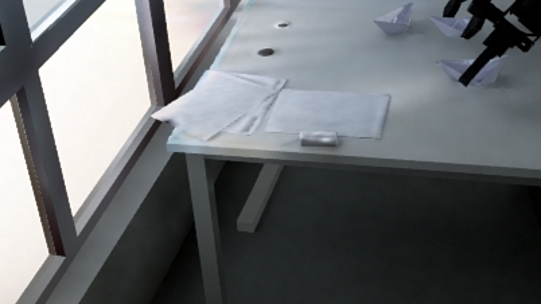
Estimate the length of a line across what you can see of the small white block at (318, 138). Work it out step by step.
Real span ≈ 9.5 cm
Edge pixels: (298, 138), (337, 138)
Apparent span = 337 − 298 = 39 px
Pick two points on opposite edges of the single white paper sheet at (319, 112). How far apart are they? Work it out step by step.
Real span ≈ 29.1 cm
Edge pixels: (273, 110), (384, 116)
Apparent span = √((384 − 273)² + (116 − 110)²) = 111 px
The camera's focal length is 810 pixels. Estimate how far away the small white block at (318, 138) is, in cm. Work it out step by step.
Distance = focal length × real span ÷ apparent span = 810 × 9.5 ÷ 39 = 197.3 cm
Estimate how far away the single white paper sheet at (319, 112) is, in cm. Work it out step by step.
Distance = focal length × real span ÷ apparent span = 810 × 29.1 ÷ 111 = 212.4 cm
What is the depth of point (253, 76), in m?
2.34
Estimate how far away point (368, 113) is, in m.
2.11
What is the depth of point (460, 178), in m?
1.96
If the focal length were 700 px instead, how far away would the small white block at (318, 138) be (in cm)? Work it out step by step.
Distance = focal length × real span ÷ apparent span = 700 × 9.5 ÷ 39 = 170.5 cm
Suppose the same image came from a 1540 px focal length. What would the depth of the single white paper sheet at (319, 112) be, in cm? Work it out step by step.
Distance = focal length × real span ÷ apparent span = 1540 × 29.1 ÷ 111 = 403.7 cm
